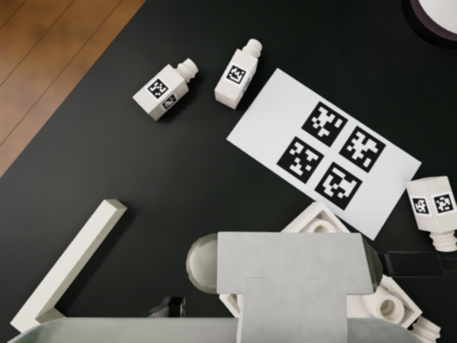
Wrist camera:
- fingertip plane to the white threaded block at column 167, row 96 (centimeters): 9.2
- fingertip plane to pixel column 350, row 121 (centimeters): 12.1
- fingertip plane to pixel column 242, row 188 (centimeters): 11.9
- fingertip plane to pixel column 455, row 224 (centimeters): 8.8
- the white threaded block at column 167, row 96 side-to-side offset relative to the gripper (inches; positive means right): -2.8
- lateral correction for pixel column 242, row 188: right
